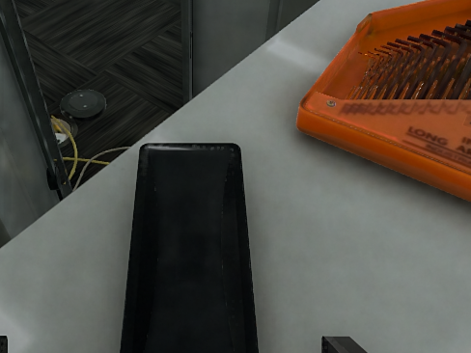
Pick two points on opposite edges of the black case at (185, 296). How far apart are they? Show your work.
Real size ≈ 4.6 cm
Edge pixels: (125, 296), (253, 296)
Size in the image = 253 − 125 = 128 px
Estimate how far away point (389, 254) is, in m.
0.216
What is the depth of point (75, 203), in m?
0.236
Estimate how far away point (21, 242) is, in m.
0.222
